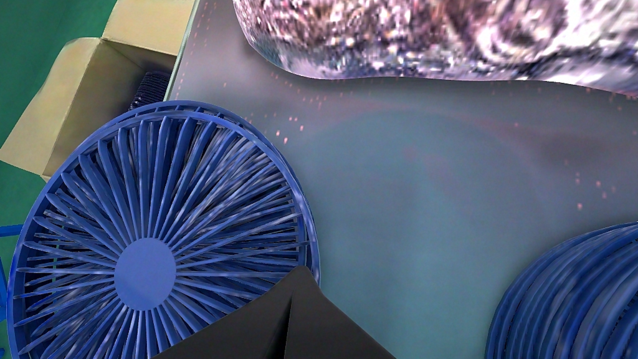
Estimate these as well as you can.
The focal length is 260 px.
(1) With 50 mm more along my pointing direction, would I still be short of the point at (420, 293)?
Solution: No.
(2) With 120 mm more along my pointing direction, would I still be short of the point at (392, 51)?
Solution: No.
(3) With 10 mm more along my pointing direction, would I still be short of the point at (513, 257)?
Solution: Yes.
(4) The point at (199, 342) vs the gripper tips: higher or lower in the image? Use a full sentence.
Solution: In the image, the point at (199, 342) appears lower than the gripper tips.
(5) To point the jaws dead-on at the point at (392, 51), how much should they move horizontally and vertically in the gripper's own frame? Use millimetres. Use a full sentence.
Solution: Lining up the fingers on the point at (392, 51) means moving them 42 mm right and 90 mm up.
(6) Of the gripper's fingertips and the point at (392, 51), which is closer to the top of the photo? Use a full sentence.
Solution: The point at (392, 51) is closer to the top edge than the gripper's fingertips.
